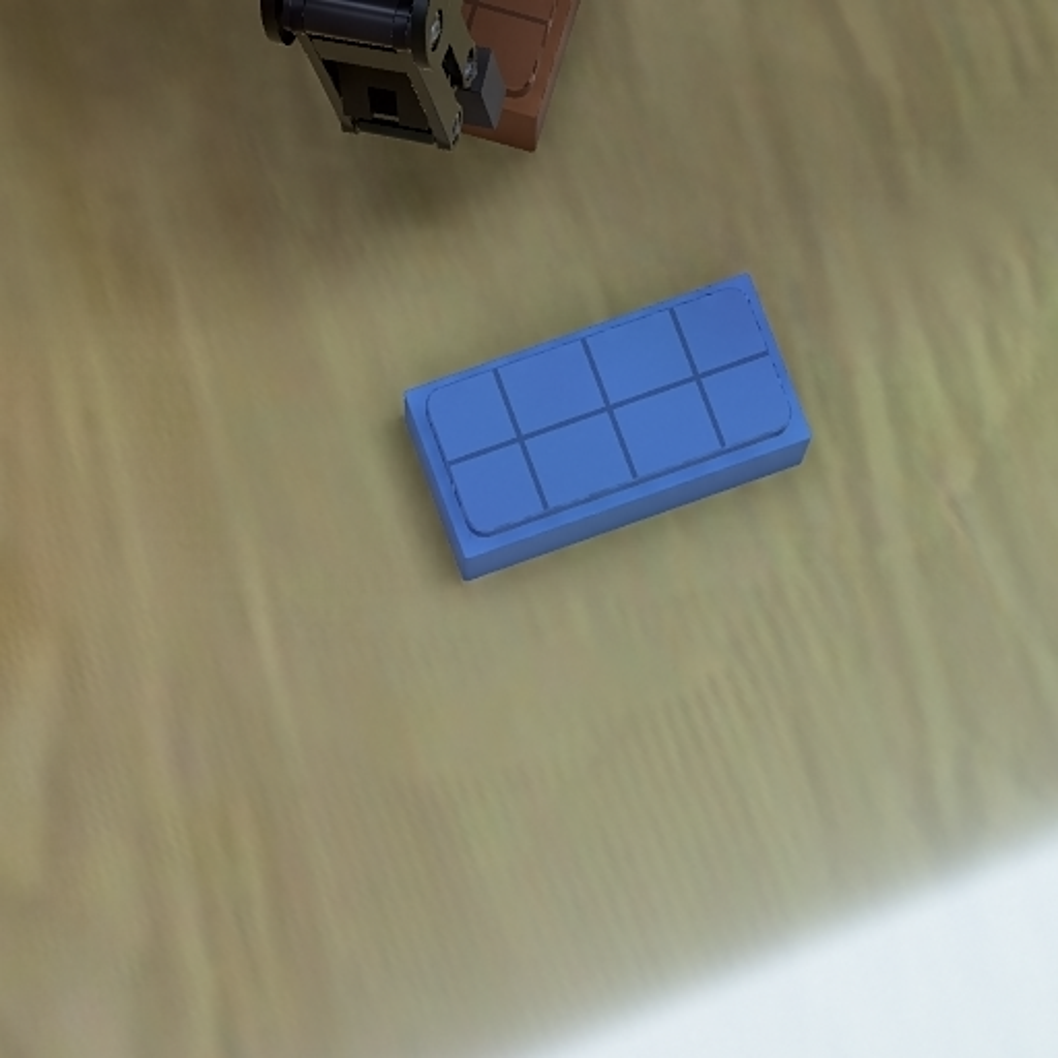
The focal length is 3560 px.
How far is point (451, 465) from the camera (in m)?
0.603
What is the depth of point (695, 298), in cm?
61.0
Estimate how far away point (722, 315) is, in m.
0.609
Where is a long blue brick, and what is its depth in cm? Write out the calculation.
Pixel: (552, 455)
Endpoints: (430, 488), (784, 363)
Span in the image = sqrt((784 - 430)^2 + (488 - 363)^2) = 375 px
Actual span: about 6.4 cm
Depth = focal length * actual span / span in the image = 3560 * 6.4 / 375 = 60.8 cm
